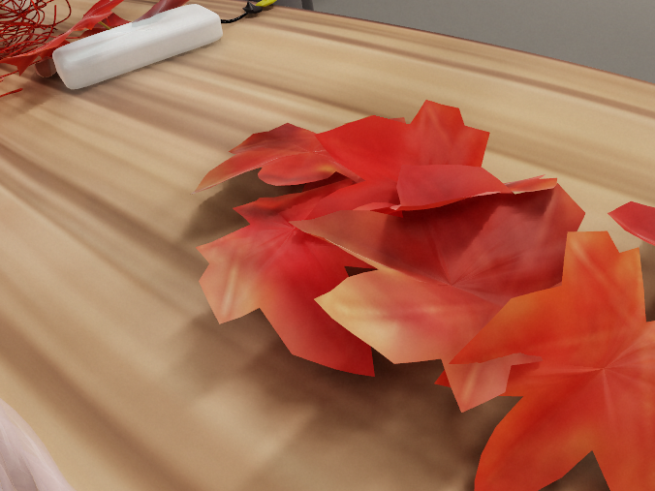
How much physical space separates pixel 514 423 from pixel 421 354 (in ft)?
0.160

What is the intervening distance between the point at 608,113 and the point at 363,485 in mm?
301

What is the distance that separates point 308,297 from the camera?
239 millimetres

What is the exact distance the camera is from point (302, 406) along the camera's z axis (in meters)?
0.236

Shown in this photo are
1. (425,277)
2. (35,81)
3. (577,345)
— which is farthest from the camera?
(35,81)

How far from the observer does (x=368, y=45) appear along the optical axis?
0.494 metres

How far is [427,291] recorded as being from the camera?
209 millimetres

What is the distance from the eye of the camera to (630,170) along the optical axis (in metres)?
0.333

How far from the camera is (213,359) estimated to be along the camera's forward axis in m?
0.256

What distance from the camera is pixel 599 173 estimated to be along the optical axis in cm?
33.3

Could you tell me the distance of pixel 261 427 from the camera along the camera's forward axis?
0.229 meters

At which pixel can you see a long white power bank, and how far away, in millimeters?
[194,29], 506 millimeters

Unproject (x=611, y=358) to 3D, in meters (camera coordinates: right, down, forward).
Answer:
(0.101, 0.042, 0.201)

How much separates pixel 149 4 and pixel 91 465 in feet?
1.887

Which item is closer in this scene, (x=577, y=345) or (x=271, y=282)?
(x=577, y=345)

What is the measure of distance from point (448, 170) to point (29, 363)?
0.670ft

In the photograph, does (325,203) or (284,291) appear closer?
(284,291)

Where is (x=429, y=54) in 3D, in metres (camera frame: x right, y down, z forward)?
(0.084, -0.150, 0.470)
